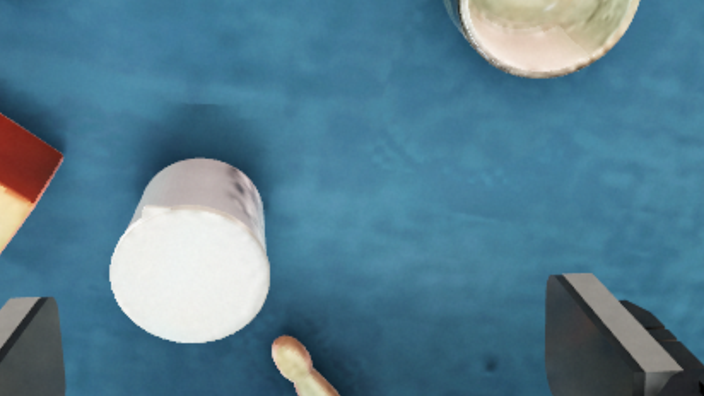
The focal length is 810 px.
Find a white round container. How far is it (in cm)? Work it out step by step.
Position in the image: (192, 186)
Opposite edges: (145, 190), (262, 209)
Span in pixels = √((262 − 145)² + (209 − 190)²) = 119 px
Real span ≈ 4.4 cm
Depth = focal length × real span ÷ span in pixels = 810 × 4.4 ÷ 119 = 29.9 cm
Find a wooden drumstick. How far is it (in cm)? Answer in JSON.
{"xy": [298, 371], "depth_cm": 33.8}
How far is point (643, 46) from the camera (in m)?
0.305
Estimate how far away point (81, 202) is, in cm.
32.1
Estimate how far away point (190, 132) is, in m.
0.311
